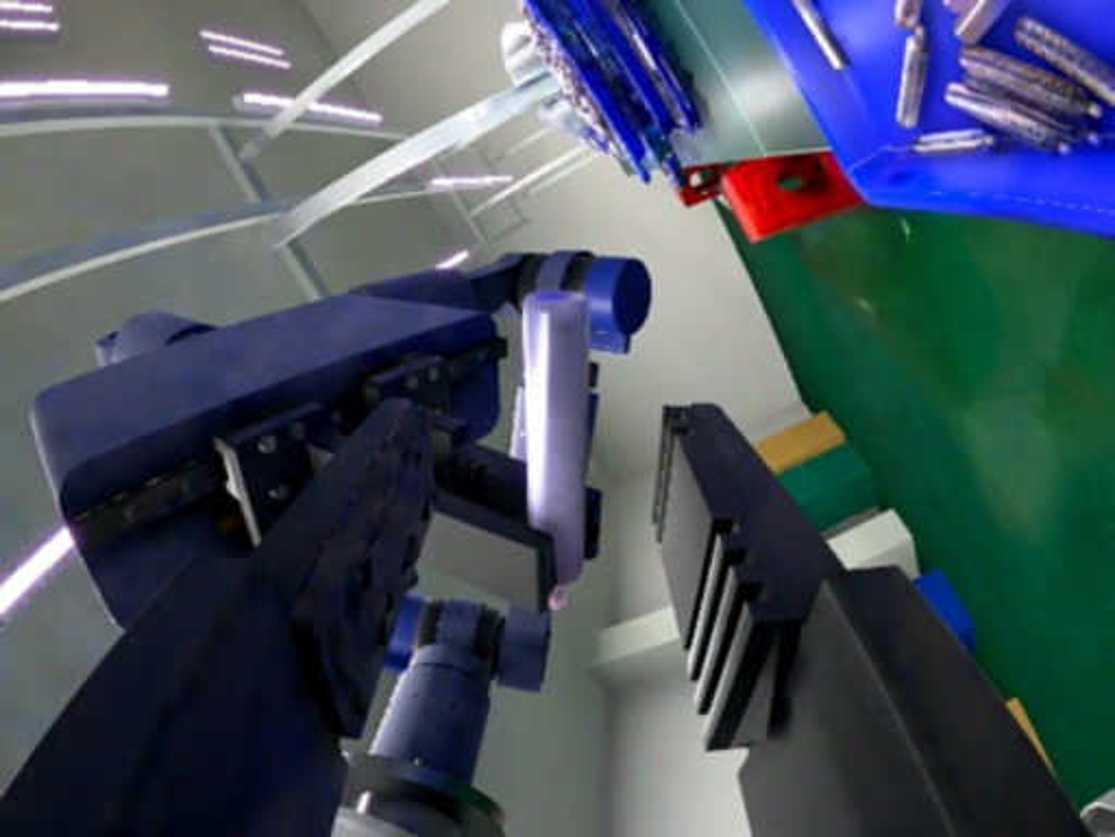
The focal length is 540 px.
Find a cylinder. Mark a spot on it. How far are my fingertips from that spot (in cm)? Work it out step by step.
Where the fingertips would meet: at (549, 460), depth ≈ 6.8 cm
Cylinder: at (554, 469), depth ≈ 9.2 cm
Forward = object depth - fingertip depth = 9.2 - 6.8 = 2.4 cm
Right of the fingertips ≈ 0.0 cm
Down from the fingertips ≈ 0.3 cm
Distance = √(forward² + right² + down²) = √(2.4² + 0.0² + 0.3²) = 2.4 cm
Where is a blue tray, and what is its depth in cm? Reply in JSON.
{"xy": [634, 18], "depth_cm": 55.4}
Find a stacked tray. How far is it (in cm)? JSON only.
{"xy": [628, 64], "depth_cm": 62.4}
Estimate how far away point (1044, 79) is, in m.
0.098
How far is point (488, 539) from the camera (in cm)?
9.7
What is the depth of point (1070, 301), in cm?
89.0
